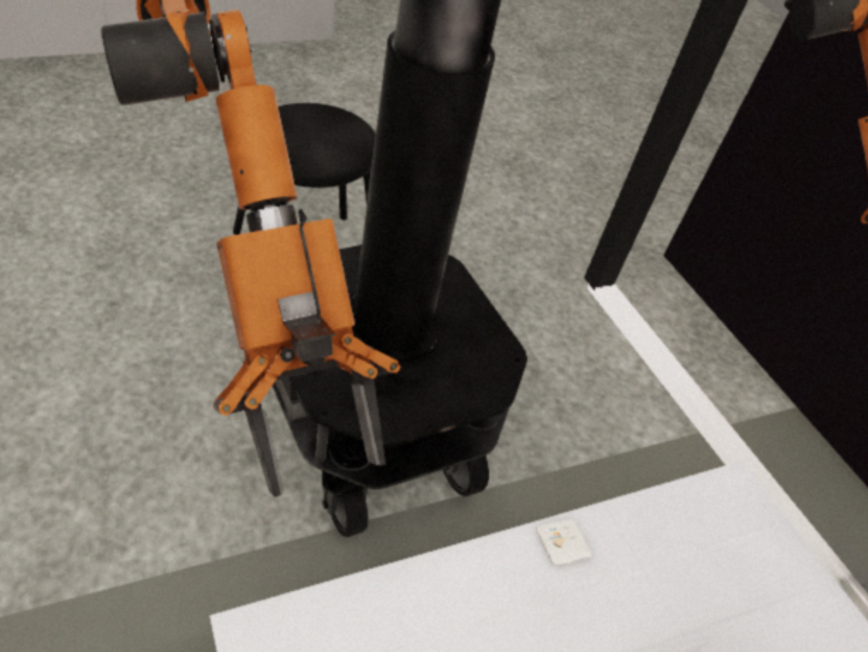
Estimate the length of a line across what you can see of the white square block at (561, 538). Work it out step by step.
Physical span ~ 5.6 cm
Edge pixels: (554, 522), (573, 561)
Span in the image = sqrt((573 - 554)**2 + (561 - 522)**2) = 43 px
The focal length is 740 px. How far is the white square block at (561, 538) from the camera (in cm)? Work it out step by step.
Distance = focal length * physical span / span in the image = 740 * 5.6 / 43 = 96.4 cm
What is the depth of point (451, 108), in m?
1.056
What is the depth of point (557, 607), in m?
0.924
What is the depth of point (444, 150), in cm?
110.7
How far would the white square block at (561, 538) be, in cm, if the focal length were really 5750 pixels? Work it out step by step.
Distance = focal length * physical span / span in the image = 5750 * 5.6 / 43 = 748.8 cm
